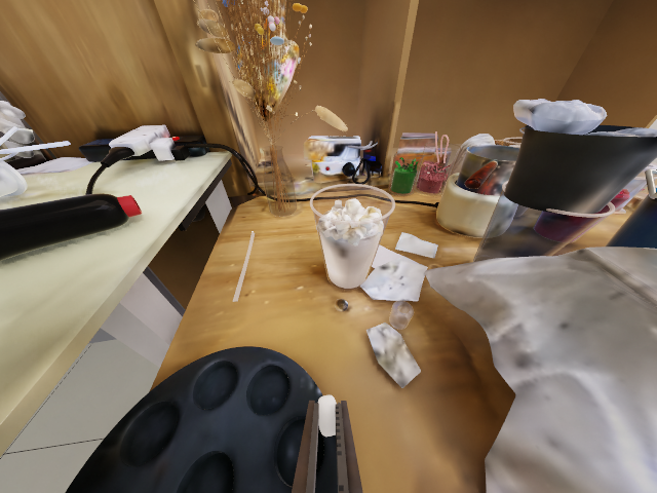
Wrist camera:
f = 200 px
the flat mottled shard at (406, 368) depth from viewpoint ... 19.0 cm
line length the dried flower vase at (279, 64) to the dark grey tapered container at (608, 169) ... 39.1 cm
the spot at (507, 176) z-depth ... 29.7 cm
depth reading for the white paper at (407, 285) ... 26.5 cm
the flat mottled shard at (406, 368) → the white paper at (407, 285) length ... 10.5 cm
